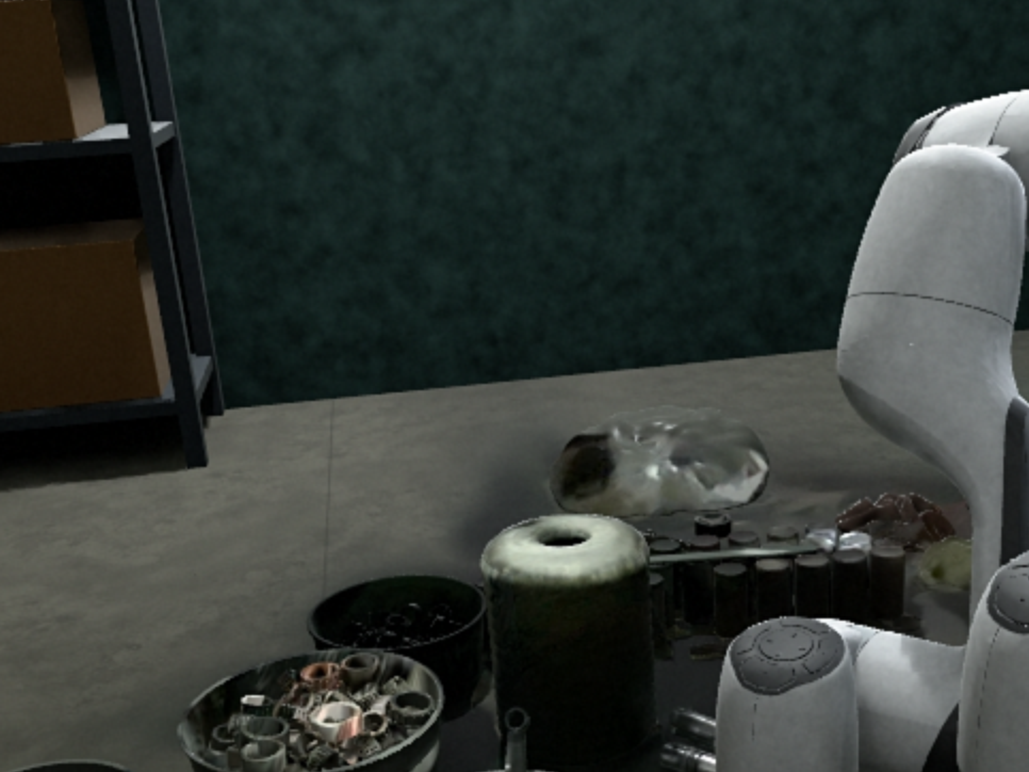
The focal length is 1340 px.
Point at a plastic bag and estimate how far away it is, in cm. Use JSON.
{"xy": [719, 453], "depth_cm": 204.0}
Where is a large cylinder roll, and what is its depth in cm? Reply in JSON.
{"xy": [542, 574], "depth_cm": 131.9}
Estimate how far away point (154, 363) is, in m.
2.382
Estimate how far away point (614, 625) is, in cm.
134.7
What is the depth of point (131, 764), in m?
1.452
